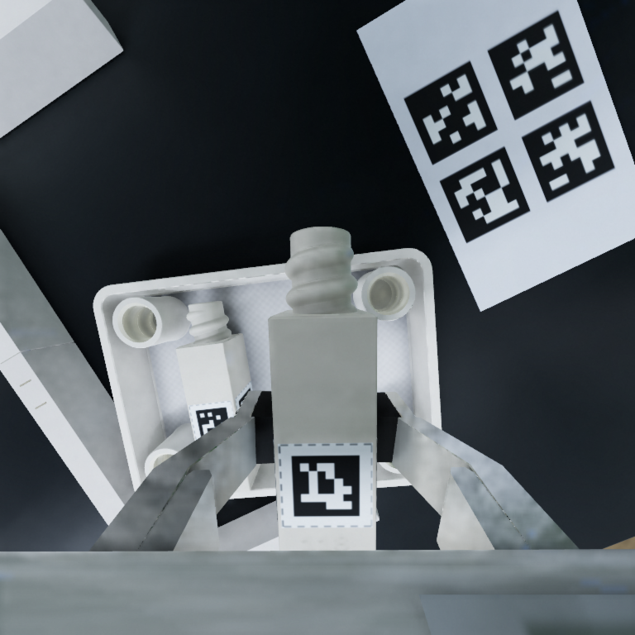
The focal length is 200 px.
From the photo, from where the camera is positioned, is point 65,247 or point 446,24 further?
point 65,247

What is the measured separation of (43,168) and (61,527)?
304 millimetres

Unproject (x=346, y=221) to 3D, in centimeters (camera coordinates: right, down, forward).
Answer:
(2.1, -7.0, 14.3)

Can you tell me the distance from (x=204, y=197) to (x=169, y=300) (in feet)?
0.262

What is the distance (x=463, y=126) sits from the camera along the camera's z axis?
0.441 feet

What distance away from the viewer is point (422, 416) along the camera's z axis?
13.6 cm

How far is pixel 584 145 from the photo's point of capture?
133mm

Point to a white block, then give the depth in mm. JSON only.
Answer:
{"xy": [333, 336], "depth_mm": 53}

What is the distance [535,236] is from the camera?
0.140 m

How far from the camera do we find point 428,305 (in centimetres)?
11.6

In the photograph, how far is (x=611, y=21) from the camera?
0.126 m

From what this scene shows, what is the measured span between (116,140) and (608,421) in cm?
42.7

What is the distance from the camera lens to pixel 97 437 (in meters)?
0.143

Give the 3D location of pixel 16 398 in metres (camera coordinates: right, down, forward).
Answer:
(-0.255, 0.068, 0.165)

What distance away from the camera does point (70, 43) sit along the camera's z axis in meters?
0.123

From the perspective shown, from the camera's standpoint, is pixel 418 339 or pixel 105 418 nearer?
pixel 418 339

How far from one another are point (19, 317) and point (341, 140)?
0.844ft

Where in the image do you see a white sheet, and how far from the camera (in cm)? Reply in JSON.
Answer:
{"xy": [533, 183], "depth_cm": 13.7}
